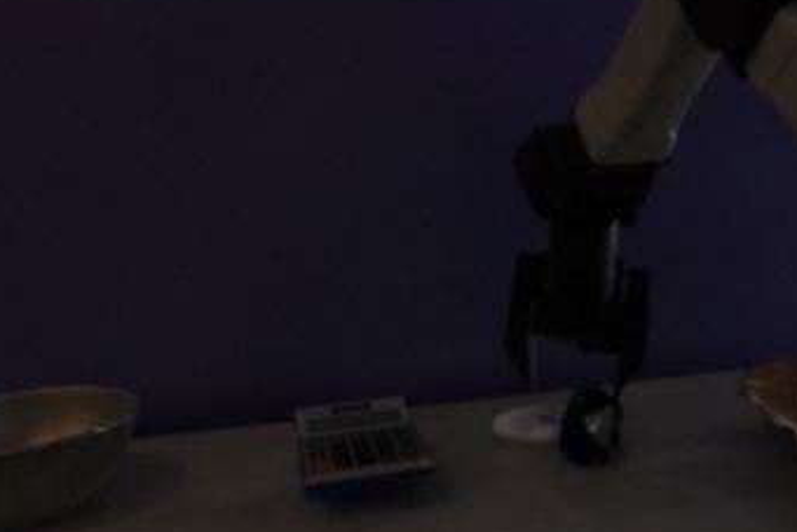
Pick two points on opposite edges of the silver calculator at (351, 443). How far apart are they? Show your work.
Physical size ≈ 9.9 cm
Edge pixels: (300, 451), (419, 433)
Apparent size = √((419 - 300)² + (451 - 433)²) = 120 px
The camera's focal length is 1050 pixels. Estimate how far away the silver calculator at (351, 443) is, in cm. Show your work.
Depth = focal length × physical size / apparent size = 1050 × 9.9 / 120 = 86.6 cm
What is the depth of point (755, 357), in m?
1.24
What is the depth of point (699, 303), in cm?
121.9
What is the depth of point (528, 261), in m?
0.98
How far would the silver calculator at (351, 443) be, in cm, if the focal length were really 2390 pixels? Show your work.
Depth = focal length × physical size / apparent size = 2390 × 9.9 / 120 = 197.2 cm
